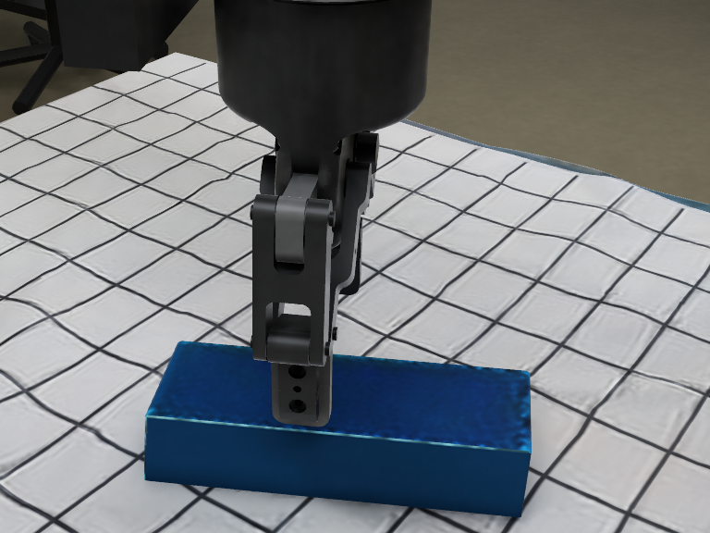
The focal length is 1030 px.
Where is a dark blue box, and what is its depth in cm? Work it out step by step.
Pixel: (204, 405)
Edge pixels: (148, 410), (531, 444)
Size in pixels = √((531 - 148)² + (444 - 410)²) = 385 px
Actual size ≈ 15.7 cm
Distance = focal length · actual size / size in pixels = 1030 · 15.7 / 385 = 42.0 cm
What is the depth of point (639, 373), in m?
0.511
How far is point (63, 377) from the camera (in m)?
0.502
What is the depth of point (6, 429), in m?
0.462
